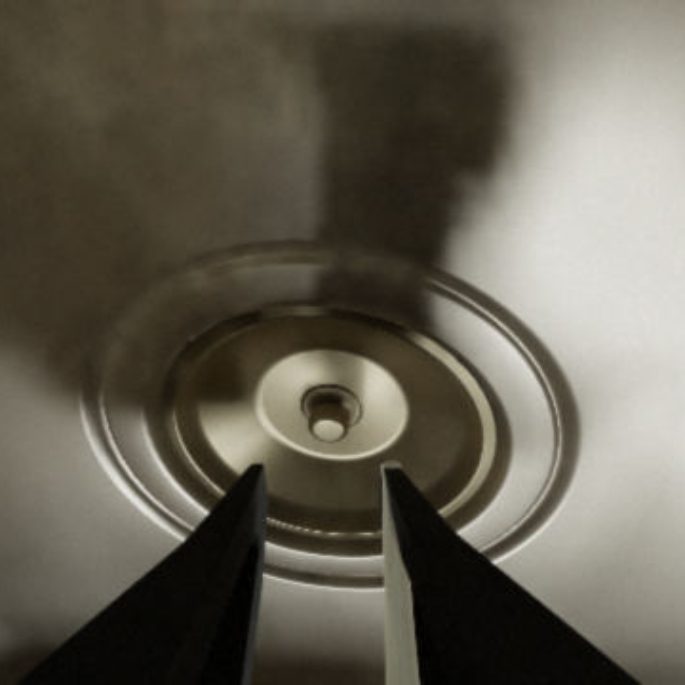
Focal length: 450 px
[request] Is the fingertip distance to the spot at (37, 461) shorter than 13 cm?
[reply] Yes.
